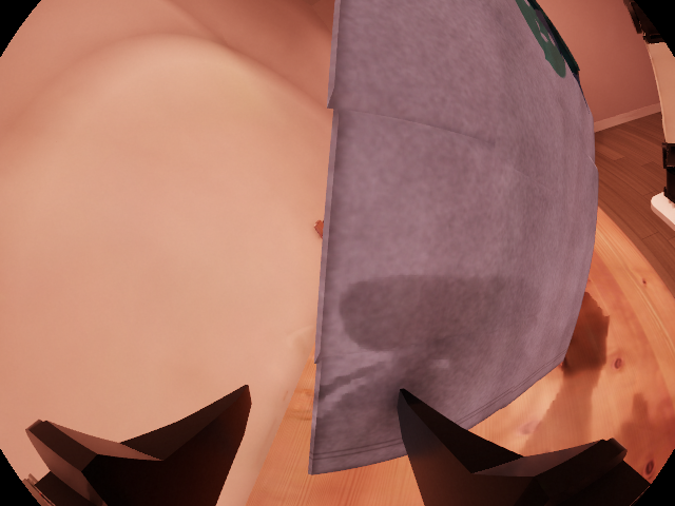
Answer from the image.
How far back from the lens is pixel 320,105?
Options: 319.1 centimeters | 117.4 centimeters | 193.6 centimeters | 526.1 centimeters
117.4 centimeters

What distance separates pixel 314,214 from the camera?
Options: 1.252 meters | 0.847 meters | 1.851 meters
0.847 meters

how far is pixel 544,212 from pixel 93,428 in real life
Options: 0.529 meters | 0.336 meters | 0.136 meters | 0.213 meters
0.529 meters

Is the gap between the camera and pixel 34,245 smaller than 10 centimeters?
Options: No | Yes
No

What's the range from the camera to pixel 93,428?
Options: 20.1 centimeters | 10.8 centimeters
20.1 centimeters

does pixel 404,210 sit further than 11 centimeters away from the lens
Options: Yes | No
No

